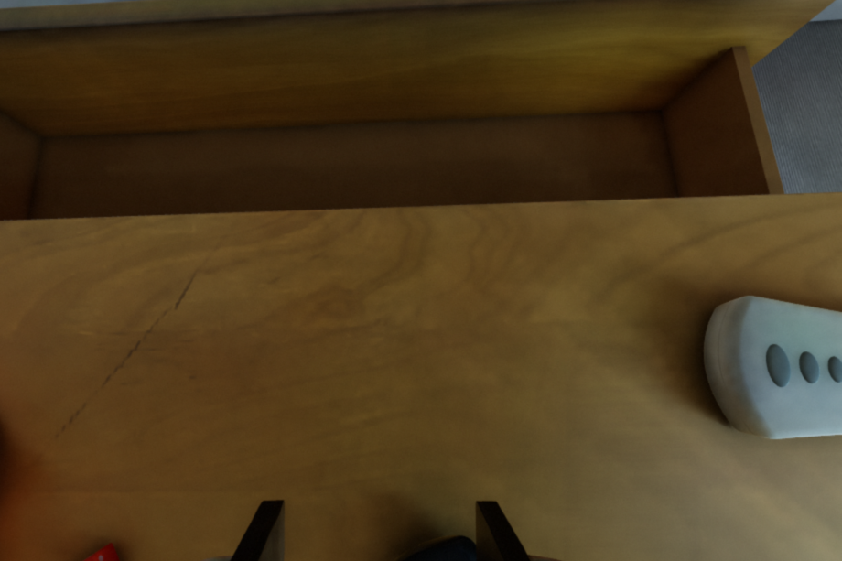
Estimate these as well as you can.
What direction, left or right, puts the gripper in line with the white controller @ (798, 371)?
right
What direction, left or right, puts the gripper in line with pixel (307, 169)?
left
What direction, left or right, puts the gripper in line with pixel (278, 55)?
left
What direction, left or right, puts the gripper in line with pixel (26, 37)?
left
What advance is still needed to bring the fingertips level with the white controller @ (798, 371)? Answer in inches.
around 1.3 inches
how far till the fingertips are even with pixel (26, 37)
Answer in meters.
around 0.179 meters
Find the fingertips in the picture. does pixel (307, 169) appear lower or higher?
higher
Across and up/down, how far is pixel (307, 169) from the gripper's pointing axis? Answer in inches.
3.0 inches left and 8.3 inches up
